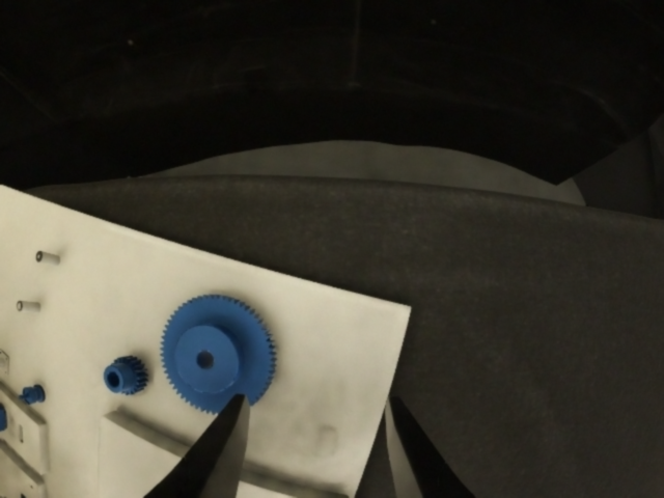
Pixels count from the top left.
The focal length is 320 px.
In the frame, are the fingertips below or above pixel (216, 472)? above
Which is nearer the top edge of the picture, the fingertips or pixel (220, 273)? pixel (220, 273)
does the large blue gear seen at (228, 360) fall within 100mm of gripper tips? yes
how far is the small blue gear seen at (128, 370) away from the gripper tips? 108mm
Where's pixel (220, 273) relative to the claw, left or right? left
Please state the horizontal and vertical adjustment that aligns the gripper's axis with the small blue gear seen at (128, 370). left by 104mm and down by 19mm
